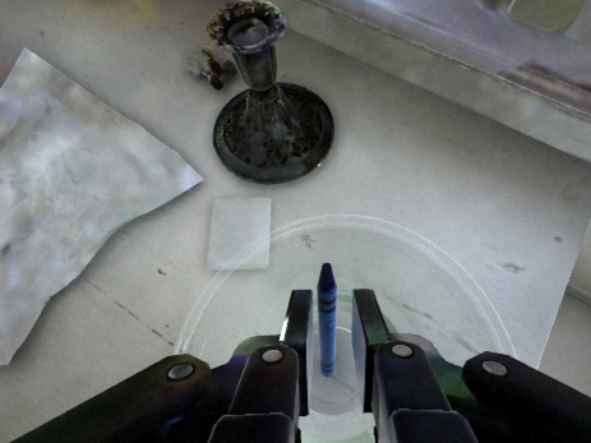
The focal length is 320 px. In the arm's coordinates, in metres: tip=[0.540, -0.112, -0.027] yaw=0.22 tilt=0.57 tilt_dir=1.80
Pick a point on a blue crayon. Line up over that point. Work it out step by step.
Blue crayon: pixel (329, 291)
Spot straight below the gripper: (332, 318)
Offset right in the image ~ -0.001 m
Offset up in the image ~ 0.008 m
Image right, in the arm's axes = (cos(yaw), sin(yaw)) = (cos(0.22), sin(0.22)) = (0.976, 0.218)
Image up, in the arm's axes = (-sin(yaw), cos(yaw)) = (-0.218, 0.976)
Move = offset right * image right + offset up * image up = -0.001 * (0.976, 0.218) + 0.008 * (-0.218, 0.976) = (-0.003, 0.008) m
Goal = tip + move = (0.540, -0.112) + (-0.003, 0.008) = (0.537, -0.104) m
Length of the move = sqrt((-0.003)**2 + 0.008**2) = 0.009 m
Lined up to begin with (within 0.02 m)? 0.009 < 0.02, so yes
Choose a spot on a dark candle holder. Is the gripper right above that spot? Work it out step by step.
Dark candle holder: pixel (273, 123)
Spot straight below the gripper: (332, 318)
Offset right in the image ~ -0.038 m
Offset up in the image ~ 0.132 m
Image right, in the arm's axes = (cos(yaw), sin(yaw)) = (cos(0.22), sin(0.22)) = (0.976, 0.218)
Image up, in the arm's axes = (-sin(yaw), cos(yaw)) = (-0.218, 0.976)
Move = offset right * image right + offset up * image up = -0.038 * (0.976, 0.218) + 0.132 * (-0.218, 0.976) = (-0.066, 0.121) m
Goal = tip + move = (0.540, -0.112) + (-0.066, 0.121) = (0.474, 0.009) m
Length of the move = sqrt((-0.066)**2 + 0.121**2) = 0.138 m
Lined up (within 0.02 m)? 0.138 >= 0.02, so no
